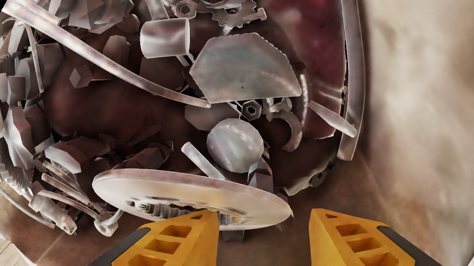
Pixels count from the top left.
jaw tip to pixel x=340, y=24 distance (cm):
15.0
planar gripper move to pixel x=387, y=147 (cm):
right 8.0 and up 2.4
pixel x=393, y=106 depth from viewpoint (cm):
9.5
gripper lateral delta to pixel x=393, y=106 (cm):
right 7.8
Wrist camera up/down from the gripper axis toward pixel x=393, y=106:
up
